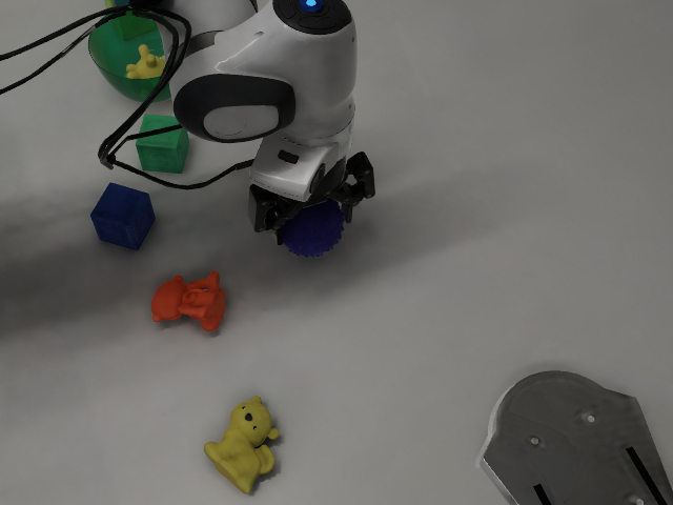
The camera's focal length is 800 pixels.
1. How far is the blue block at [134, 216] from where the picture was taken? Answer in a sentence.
That's 971 mm.
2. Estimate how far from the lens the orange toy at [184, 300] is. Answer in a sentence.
The orange toy at [184, 300] sits about 930 mm away.
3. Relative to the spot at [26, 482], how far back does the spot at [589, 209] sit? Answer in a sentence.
The spot at [589, 209] is 215 mm farther back.
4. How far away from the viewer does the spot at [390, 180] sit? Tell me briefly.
About 1081 mm from the camera.
